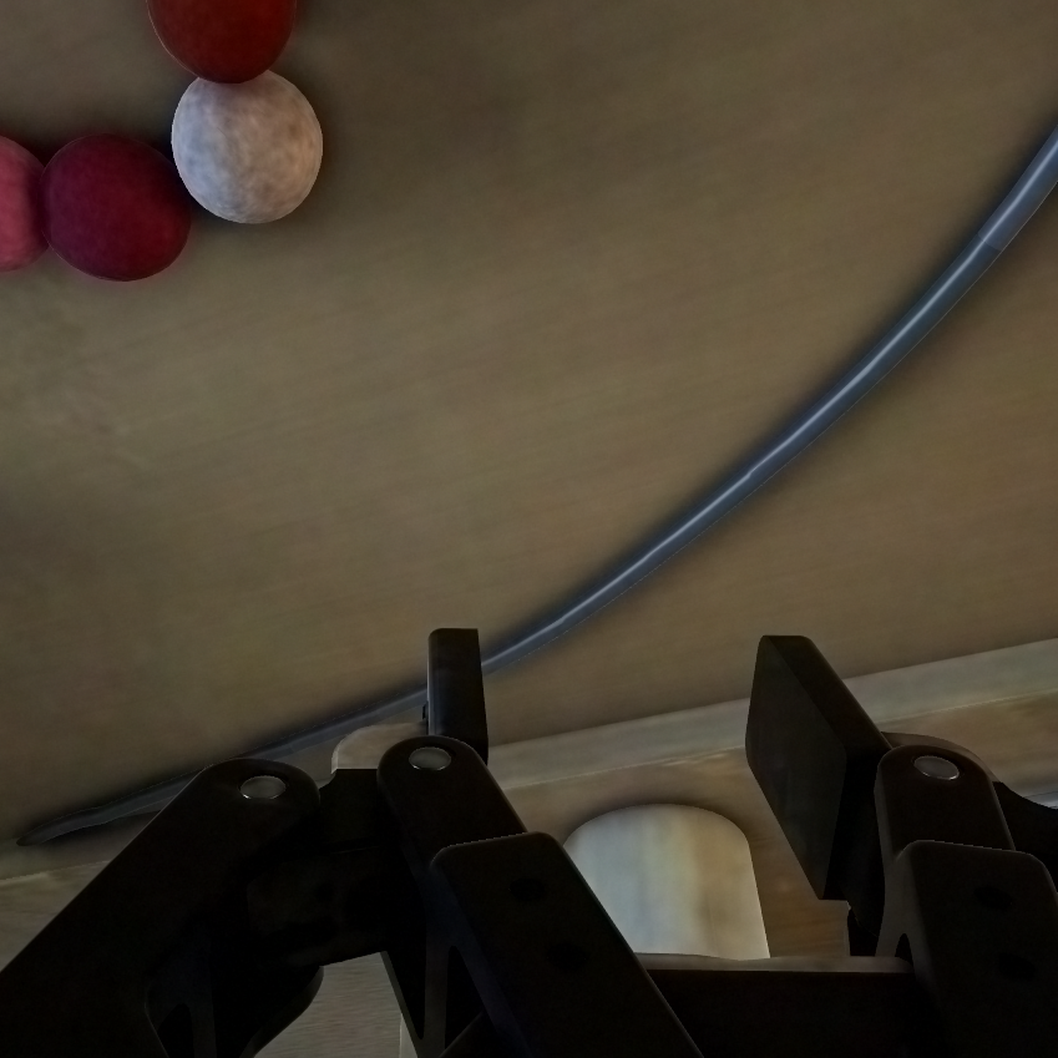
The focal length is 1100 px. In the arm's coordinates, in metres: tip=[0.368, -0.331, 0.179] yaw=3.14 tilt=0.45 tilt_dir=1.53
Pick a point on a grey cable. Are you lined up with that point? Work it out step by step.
Grey cable: pixel (982, 248)
Spot straight below the gripper: (569, 300)
Offset right in the picture: about 0.080 m
Offset up in the picture: about 0.018 m
Picture right, in the arm's axes = (cos(yaw), sin(yaw)) = (cos(3.14), sin(3.14)) = (-1.000, 0.002)
Picture up, in the arm's axes = (-sin(yaw), cos(yaw)) = (-0.002, -1.000)
Move = offset right * picture right + offset up * picture up = 0.080 * (-1.000, 0.002) + 0.018 * (-0.002, -1.000) = (-0.080, -0.018) m
New position = tip + move = (0.368, -0.331) + (-0.080, -0.018) = (0.288, -0.349) m
Length of the move = sqrt((-0.080)^2 + (-0.018)^2) = 0.082 m
Lined up (within 0.02 m)? 0.082 >= 0.02, so no
